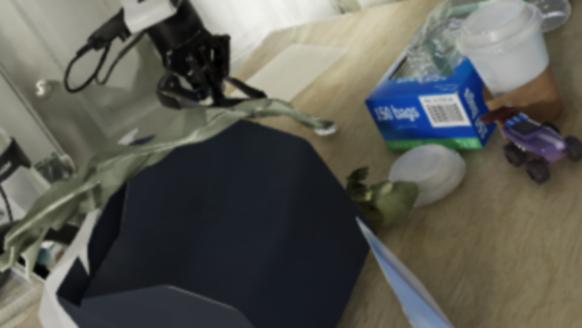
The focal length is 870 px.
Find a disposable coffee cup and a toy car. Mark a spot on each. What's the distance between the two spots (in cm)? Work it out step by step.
Disposable coffee cup: pixel (522, 64), depth: about 90.1 cm
Toy car: pixel (538, 134), depth: about 86.3 cm
Difference in the image plane: about 7.2 cm
Depth difference = 90.1 - 86.3 = 3.8 cm
Straight-line distance = sqrt(difference in the image plane^2 + depth difference^2) = sqrt(7.2^2 + 3.8^2) = 8.1 cm
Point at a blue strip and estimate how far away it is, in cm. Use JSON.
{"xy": [396, 274], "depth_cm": 74.4}
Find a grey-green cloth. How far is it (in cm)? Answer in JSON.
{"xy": [100, 175], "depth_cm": 67.2}
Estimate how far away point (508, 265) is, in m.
0.793
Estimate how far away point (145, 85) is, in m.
2.169
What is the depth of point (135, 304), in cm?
75.6
